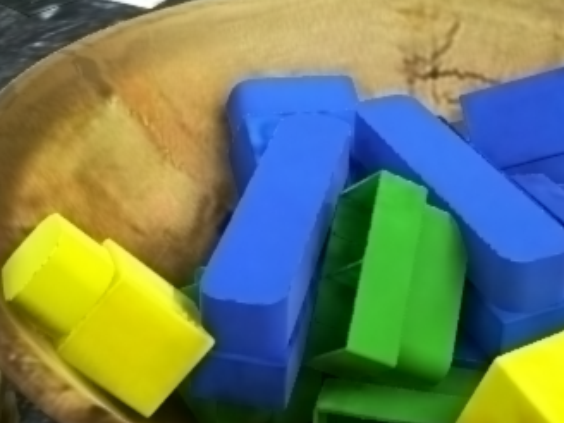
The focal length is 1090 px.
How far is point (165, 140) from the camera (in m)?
0.473
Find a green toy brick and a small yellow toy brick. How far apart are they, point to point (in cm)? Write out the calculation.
Green toy brick: pixel (368, 270), depth: about 34.7 cm
Small yellow toy brick: pixel (128, 317), depth: about 32.1 cm
Gap in the image plane: about 7.3 cm
Depth gap = 34.7 - 32.1 = 2.6 cm
Distance = sqrt(gap in the image plane^2 + depth gap^2) = sqrt(7.3^2 + 2.6^2) = 7.7 cm
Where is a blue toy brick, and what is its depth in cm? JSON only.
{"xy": [257, 251], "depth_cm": 34.8}
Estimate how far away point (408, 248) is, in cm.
35.7
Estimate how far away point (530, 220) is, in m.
0.366
